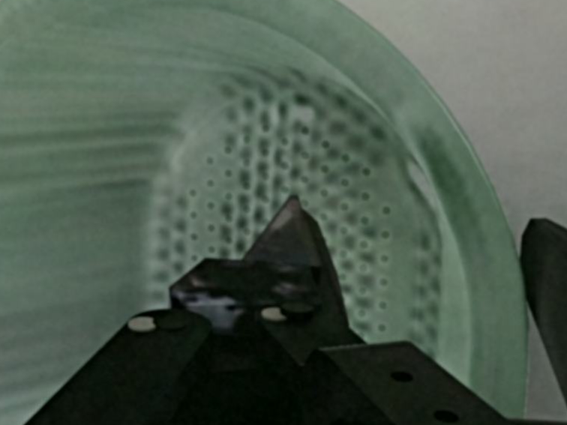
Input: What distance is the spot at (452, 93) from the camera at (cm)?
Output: Estimated at 26.8 cm.
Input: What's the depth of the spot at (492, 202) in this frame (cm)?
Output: Estimated at 17.3 cm.
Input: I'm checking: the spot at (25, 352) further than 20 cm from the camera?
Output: yes
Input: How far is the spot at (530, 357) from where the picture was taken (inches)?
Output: Depth: 10.9 in.
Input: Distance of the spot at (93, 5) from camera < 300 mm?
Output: yes
